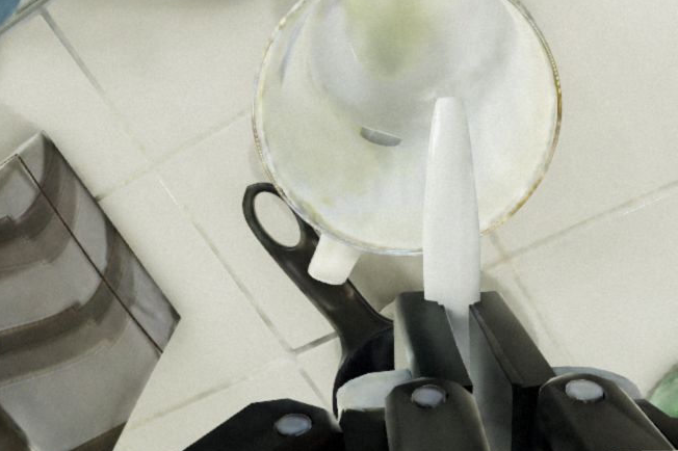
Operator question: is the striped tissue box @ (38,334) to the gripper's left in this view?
Yes.
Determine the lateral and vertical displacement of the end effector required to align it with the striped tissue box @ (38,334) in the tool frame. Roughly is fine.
Left: 0.12 m / down: 0.07 m.
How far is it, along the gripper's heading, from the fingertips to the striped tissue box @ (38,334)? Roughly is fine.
About 0.17 m.
